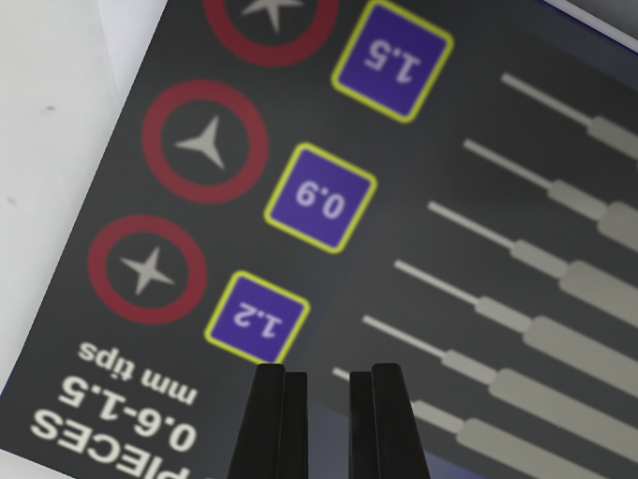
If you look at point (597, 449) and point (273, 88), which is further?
point (597, 449)

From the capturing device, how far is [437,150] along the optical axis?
0.616ft

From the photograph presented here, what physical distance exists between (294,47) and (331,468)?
9.4 cm

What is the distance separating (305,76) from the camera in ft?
0.600

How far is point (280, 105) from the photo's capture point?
185 mm

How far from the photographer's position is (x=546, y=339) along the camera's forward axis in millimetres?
203

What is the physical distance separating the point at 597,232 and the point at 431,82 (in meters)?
0.045

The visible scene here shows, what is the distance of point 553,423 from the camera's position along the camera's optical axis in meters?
0.212

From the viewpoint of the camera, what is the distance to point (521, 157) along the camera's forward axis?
0.615 feet

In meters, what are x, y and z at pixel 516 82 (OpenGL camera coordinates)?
(0.036, 0.029, -0.182)

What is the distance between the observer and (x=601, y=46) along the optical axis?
179 mm

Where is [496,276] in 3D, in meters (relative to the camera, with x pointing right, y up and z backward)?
(0.036, -0.007, -0.198)

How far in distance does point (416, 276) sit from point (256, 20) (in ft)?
0.195

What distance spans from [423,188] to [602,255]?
0.038 m

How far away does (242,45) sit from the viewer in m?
0.181

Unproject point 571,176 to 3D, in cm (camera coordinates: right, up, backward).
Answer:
(4.8, 1.2, -18.9)

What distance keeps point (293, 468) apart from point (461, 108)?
0.091m

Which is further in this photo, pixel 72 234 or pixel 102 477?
pixel 102 477

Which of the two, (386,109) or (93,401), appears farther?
(93,401)

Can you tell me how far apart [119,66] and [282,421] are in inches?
4.50

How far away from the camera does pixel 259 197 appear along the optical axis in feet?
0.633
